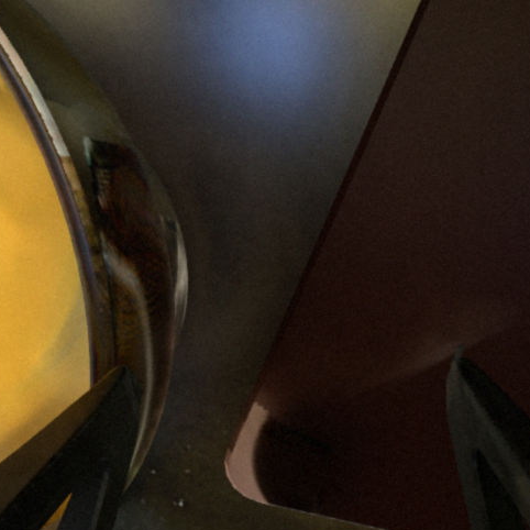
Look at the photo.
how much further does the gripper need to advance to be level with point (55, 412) Approximately 47 millimeters.
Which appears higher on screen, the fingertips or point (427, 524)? The fingertips are higher in the shot.
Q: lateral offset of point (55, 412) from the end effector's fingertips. Should be 112 millimeters left.
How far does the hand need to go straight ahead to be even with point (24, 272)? It's 76 millimeters.
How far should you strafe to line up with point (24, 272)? It's 119 millimeters left.
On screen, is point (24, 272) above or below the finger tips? In the photo, point (24, 272) is above the finger tips.
